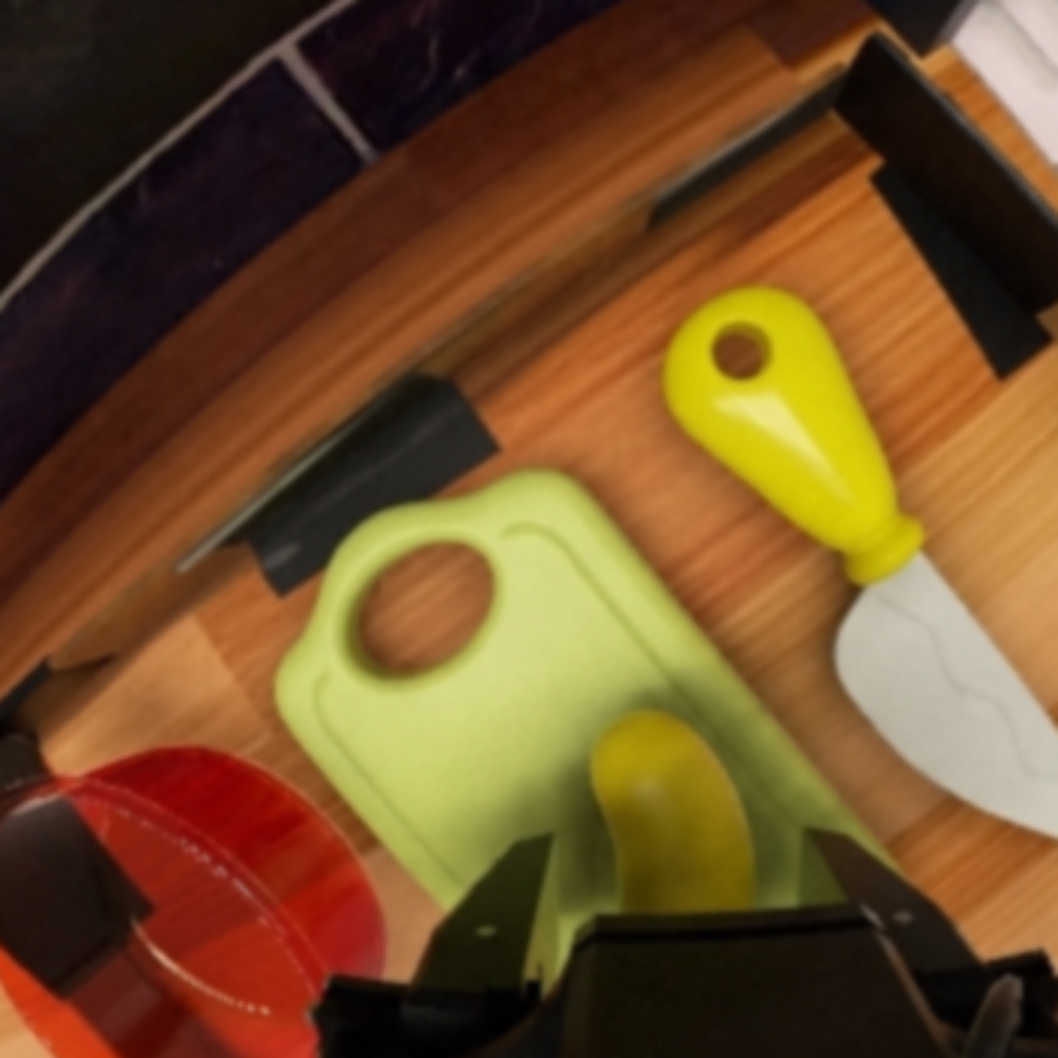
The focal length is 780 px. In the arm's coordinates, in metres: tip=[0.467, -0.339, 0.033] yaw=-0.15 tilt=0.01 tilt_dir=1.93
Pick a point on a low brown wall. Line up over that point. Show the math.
Low brown wall: at (467, 345)
Going straight down, the gripper lands at: (677, 870)
Gap right in the image: about -0.038 m
Gap up in the image: about 0.099 m
Image right, in the arm's axes = (cos(yaw), sin(yaw)) = (cos(-0.15), sin(-0.15)) = (0.989, -0.149)
Image up, in the arm's axes = (-sin(yaw), cos(yaw)) = (0.149, 0.989)
Move = gap right * image right + gap up * image up = -0.038 * (0.989, -0.149) + 0.099 * (0.149, 0.989) = (-0.023, 0.104) m
New position = tip + move = (0.467, -0.339) + (-0.023, 0.104) = (0.444, -0.235) m
Distance to move = sqrt((-0.023)^2 + 0.104^2) = 0.107 m
Lined up already (within 0.02 m)? 0.107 >= 0.02, so no
